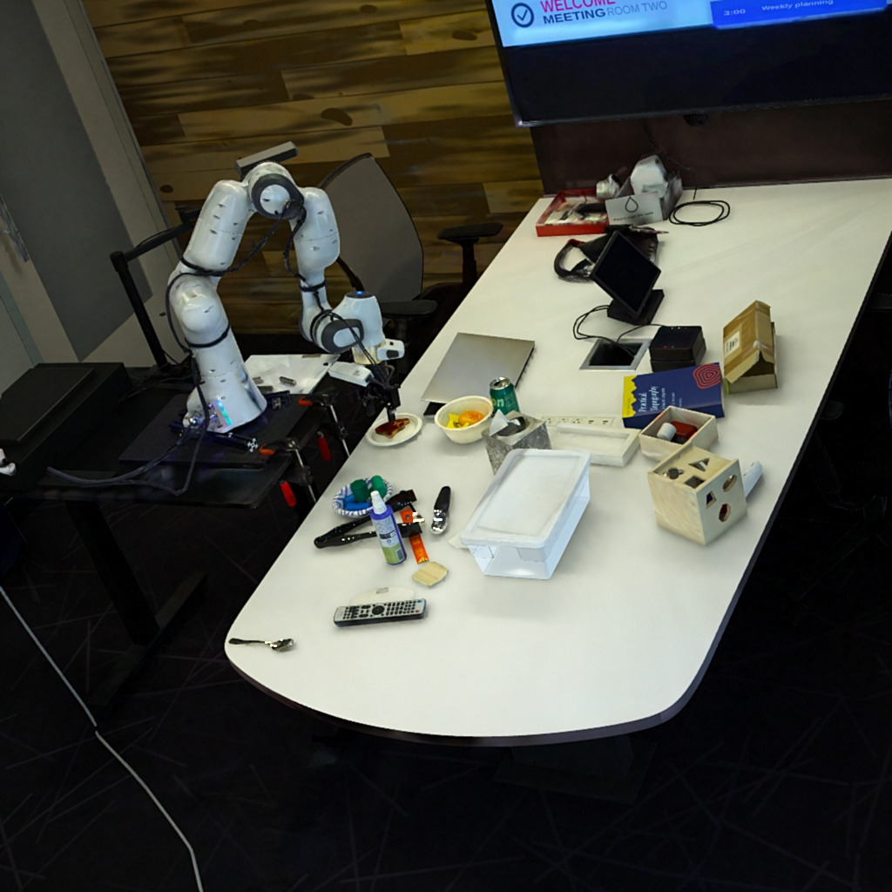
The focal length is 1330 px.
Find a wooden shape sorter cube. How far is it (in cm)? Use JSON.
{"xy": [684, 502], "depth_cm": 277.5}
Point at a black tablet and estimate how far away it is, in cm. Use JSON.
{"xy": [618, 270], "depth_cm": 363.3}
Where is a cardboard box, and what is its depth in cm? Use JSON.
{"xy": [744, 362], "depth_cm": 319.8}
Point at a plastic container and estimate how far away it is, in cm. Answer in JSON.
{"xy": [548, 475], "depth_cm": 295.4}
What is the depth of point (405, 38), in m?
4.786
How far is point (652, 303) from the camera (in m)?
3.683
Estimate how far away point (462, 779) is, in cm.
345.6
